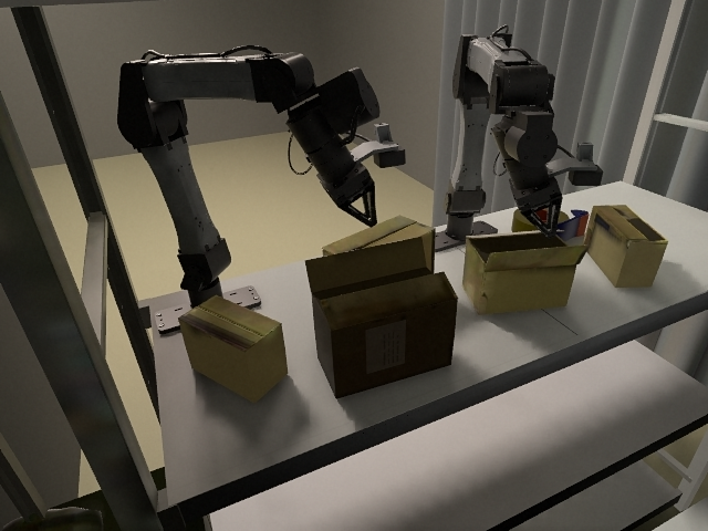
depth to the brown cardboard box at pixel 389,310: 68 cm
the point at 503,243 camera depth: 90 cm
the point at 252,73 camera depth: 63 cm
